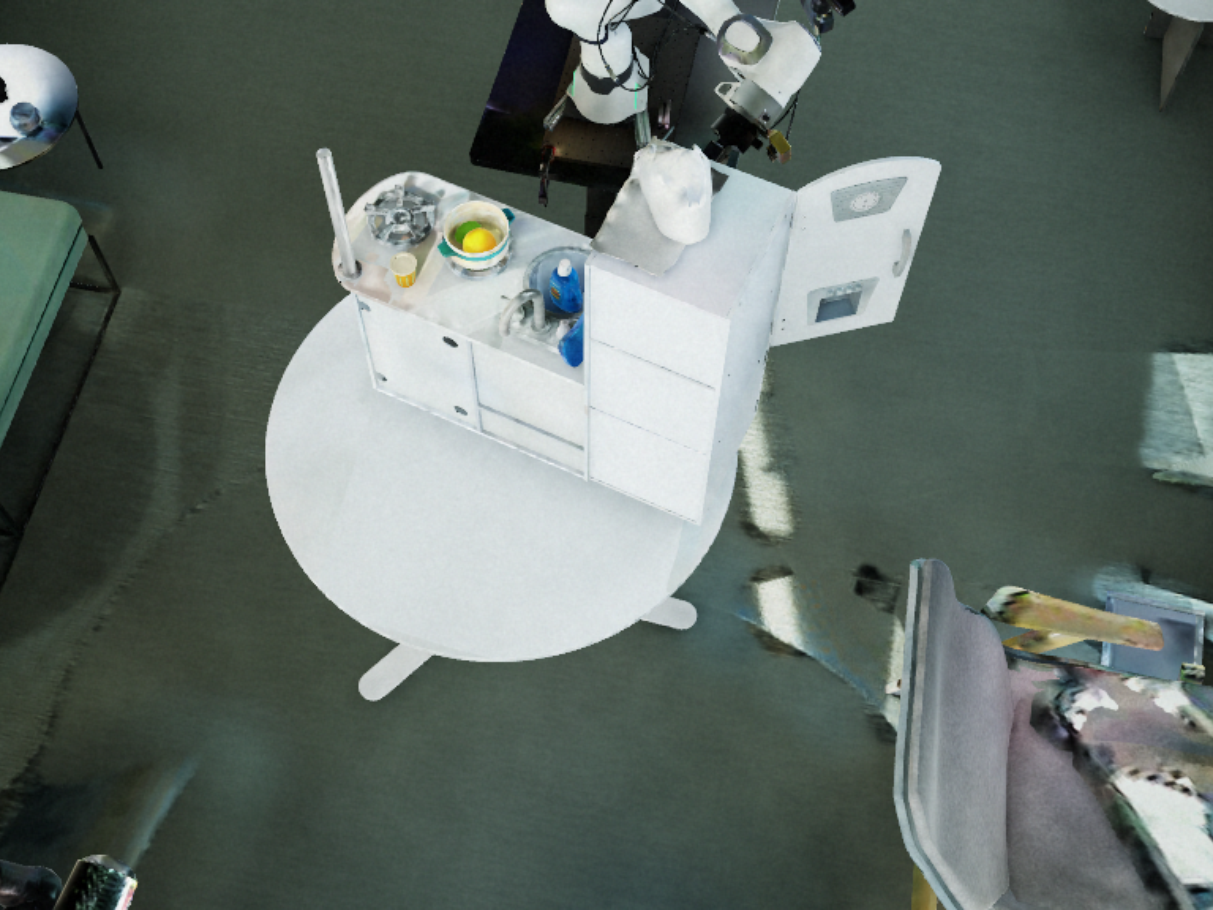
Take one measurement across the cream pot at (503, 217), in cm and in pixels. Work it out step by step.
Real size ≈ 13.6 cm
Edge pixels: (467, 268), (485, 202)
Apparent size = √((485 − 467)² + (268 − 202)²) = 68 px
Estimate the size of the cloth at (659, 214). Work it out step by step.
Real size ≈ 22.0 cm
Edge pixels: (634, 265), (696, 145)
Apparent size = √((696 − 634)² + (265 − 145)²) = 135 px
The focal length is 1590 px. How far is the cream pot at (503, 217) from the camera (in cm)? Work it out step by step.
Distance = focal length × real size ÷ apparent size = 1590 × 13.6 ÷ 68 = 318.0 cm
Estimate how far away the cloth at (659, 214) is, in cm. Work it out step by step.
Distance = focal length × real size ÷ apparent size = 1590 × 22.0 ÷ 135 = 259.1 cm
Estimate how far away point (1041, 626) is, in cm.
331.9
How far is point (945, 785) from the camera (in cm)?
305.1
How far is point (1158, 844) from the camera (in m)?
3.247
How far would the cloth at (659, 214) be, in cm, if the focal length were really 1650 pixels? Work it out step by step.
Distance = focal length × real size ÷ apparent size = 1650 × 22.0 ÷ 135 = 268.9 cm
